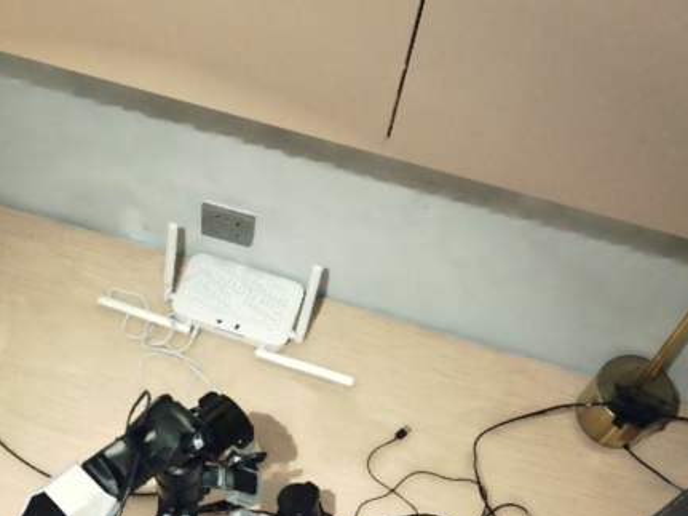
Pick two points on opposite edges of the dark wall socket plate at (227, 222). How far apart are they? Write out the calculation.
Real size ≈ 8.7 cm
Edge pixels: (201, 217), (254, 231)
Size in pixels = √((254 - 201)² + (231 - 217)²) = 55 px
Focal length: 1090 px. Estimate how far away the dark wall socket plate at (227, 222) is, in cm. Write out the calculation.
Distance from the camera = focal length · real size / size in pixels = 1090 · 8.7 / 55 = 172.4 cm
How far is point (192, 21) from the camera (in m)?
0.92
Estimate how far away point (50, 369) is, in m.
1.77
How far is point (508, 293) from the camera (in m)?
1.64
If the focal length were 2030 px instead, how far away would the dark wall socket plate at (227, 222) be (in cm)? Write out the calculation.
Distance from the camera = focal length · real size / size in pixels = 2030 · 8.7 / 55 = 321.1 cm
